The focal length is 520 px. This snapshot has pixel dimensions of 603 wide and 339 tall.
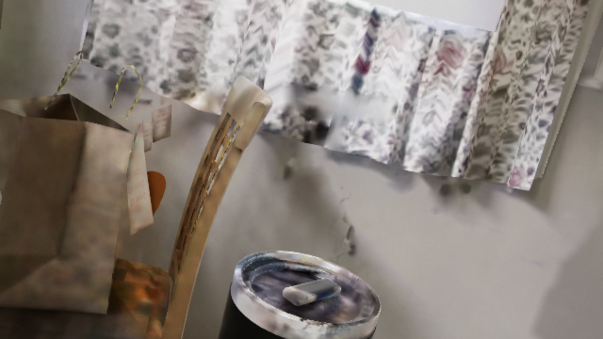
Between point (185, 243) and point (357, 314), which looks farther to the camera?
point (185, 243)

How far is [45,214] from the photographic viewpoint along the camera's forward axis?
3.161ft

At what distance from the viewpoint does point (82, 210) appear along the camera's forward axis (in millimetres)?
985

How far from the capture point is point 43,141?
924 millimetres

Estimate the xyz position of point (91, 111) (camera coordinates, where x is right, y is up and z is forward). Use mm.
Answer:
(-433, 120, 1072)

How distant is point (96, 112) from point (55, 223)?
236mm

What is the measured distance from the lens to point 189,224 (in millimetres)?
1209

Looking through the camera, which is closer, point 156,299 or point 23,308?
point 23,308

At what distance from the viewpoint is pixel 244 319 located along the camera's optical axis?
0.27 m

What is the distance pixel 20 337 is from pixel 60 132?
37.0 centimetres

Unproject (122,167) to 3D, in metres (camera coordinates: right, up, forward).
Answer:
(-0.332, 0.004, 0.964)

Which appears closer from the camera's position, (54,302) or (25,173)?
(25,173)

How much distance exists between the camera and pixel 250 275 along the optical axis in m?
0.30

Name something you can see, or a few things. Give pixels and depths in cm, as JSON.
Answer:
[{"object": "paper bag", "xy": [66, 180], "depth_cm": 97.0}]

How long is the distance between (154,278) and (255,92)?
0.51 metres

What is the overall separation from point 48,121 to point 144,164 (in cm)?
18.1

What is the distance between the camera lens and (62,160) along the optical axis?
0.95 metres

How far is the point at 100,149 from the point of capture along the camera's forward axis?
96.7 cm
